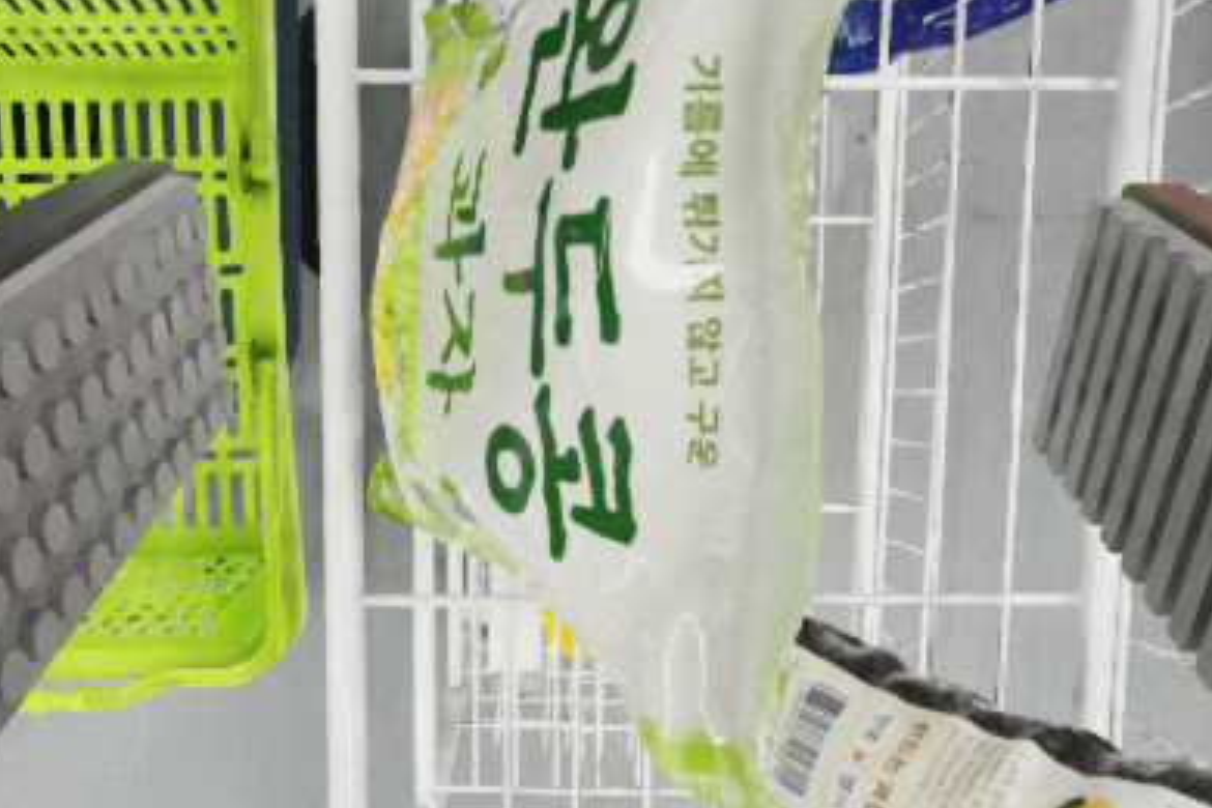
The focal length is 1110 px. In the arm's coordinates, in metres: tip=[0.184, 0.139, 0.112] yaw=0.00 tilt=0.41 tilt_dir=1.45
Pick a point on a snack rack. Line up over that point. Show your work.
Snack rack: at (340, 470)
Where the gripper would land: (598, 333)
Offset right in the image ≈ -0.074 m
Offset up in the image ≈ -0.036 m
Image right, in the arm's axes = (cos(yaw), sin(yaw)) = (cos(0.00), sin(0.00)) = (1.000, 0.000)
Image up, in the arm's axes = (-sin(yaw), cos(yaw)) = (0.000, 1.000)
Move = offset right · image right + offset up · image up = -0.074 · (1.000, 0.000) + (-0.036) · (0.000, 1.000) = (-0.074, -0.036) m
Target = tip + move = (0.184, 0.139) + (-0.074, -0.036) = (0.110, 0.103) m
Distance to move = √((-0.074)² + (-0.036)²) = 0.082 m
Already lined up (within 0.02 m)? 0.082 ≥ 0.02, so no
